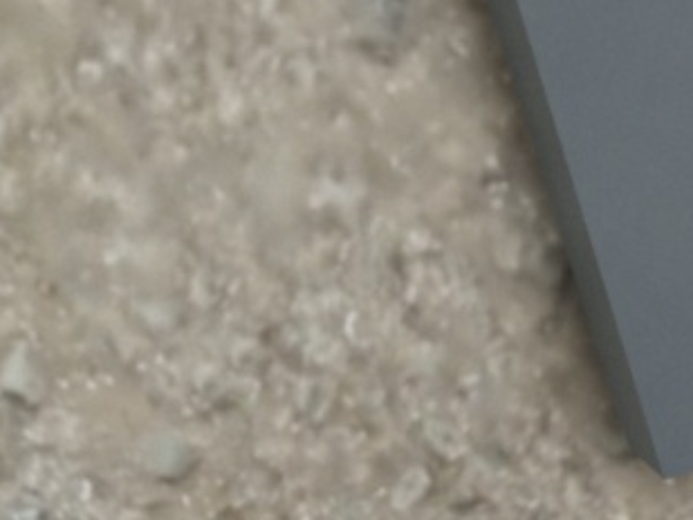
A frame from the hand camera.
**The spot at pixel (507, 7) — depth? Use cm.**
10.7 cm.

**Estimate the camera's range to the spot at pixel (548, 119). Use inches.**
Depth: 4.1 in.

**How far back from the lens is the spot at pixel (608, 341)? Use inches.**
Roughly 4.2 in.

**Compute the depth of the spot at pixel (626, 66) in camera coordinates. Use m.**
It's roughly 0.102 m from the lens.

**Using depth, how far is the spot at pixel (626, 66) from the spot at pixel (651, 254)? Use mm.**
Roughly 36 mm.

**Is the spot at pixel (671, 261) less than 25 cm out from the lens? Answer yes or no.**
Yes

